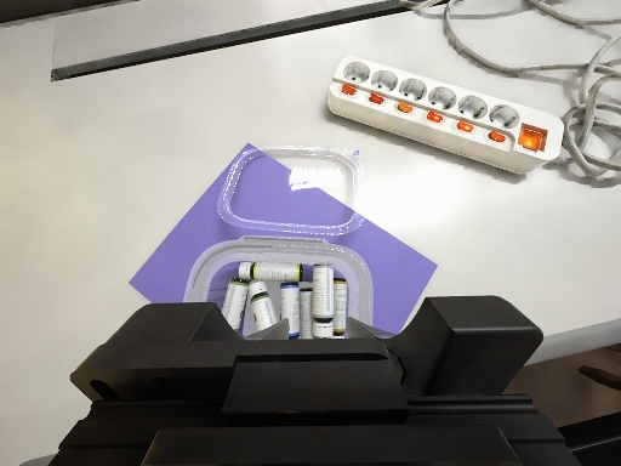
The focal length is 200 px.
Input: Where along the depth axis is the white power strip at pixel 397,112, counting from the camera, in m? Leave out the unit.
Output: 0.282
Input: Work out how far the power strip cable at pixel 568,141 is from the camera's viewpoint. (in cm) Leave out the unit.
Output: 27.6
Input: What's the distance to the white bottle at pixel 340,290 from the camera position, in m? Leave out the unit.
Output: 0.238
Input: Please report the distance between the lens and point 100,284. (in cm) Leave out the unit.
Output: 27.4
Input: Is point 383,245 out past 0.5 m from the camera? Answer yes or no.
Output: No.
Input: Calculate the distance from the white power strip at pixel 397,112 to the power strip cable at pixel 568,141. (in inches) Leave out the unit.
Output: 9.3
